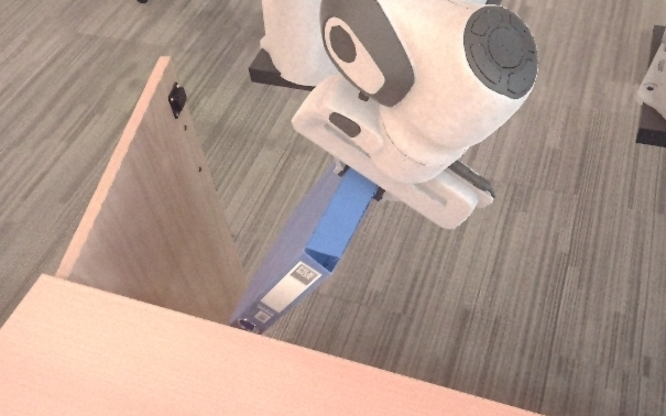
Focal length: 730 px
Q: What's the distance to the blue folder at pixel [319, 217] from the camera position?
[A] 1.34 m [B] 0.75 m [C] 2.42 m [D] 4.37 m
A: [B] 0.75 m
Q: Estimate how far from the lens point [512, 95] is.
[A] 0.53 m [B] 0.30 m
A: [A] 0.53 m
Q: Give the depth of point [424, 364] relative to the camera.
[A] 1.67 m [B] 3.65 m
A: [A] 1.67 m
